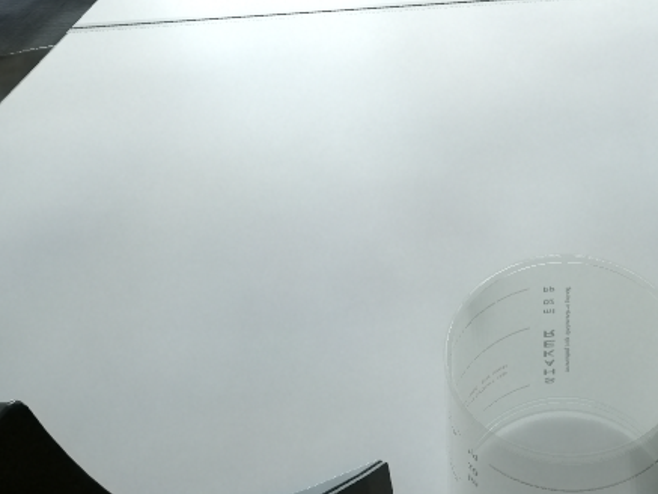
Query: What distance is point (217,398) from the camera at? I need it in metres. No need to be exact.
Result: around 0.34 m
Query: Point (313,134) closer than the clear cup near (536,410)? Reply YES or NO.
Result: NO
Query: Can you tell how far point (8,222) is from the camera? I need it in metres. No need to be exact.
Result: around 0.48 m
Query: Find the depth of point (128,127). I need it in metres. No need to be exact.
Result: around 0.54 m
Query: Point (205,88) or point (8,243), which one's closer?
Result: point (8,243)
Query: Would you say point (329,193) lies more than 0.7 m from where the camera is? Reply YES or NO.
Result: NO
